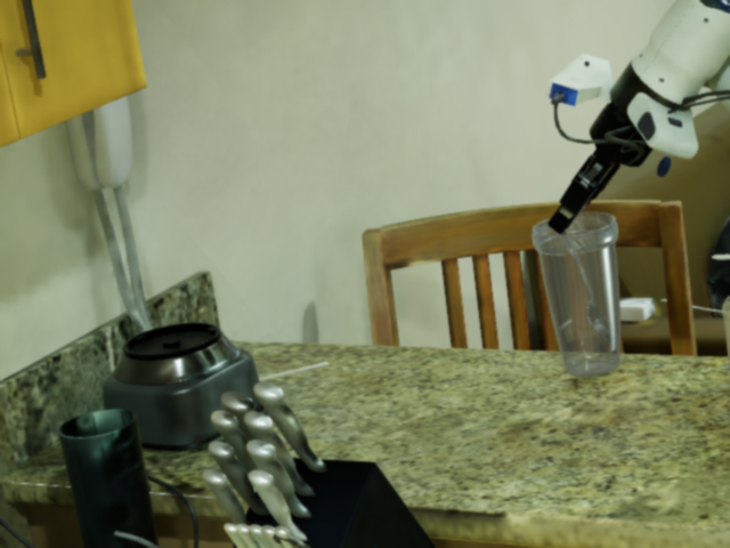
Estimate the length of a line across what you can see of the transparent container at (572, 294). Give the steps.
Real size ≈ 8.7 cm
Edges: (546, 295), (619, 293)
Size in pixels = sqrt((619 - 546)^2 + (295 - 293)^2) = 73 px
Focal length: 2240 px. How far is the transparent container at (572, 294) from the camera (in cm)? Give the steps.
Depth = focal length * real size / size in pixels = 2240 * 8.7 / 73 = 267.0 cm
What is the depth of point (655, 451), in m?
2.45
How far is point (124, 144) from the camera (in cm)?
283.3
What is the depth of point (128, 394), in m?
2.69
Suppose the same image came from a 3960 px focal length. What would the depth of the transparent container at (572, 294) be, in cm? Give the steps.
Depth = focal length * real size / size in pixels = 3960 * 8.7 / 73 = 471.9 cm
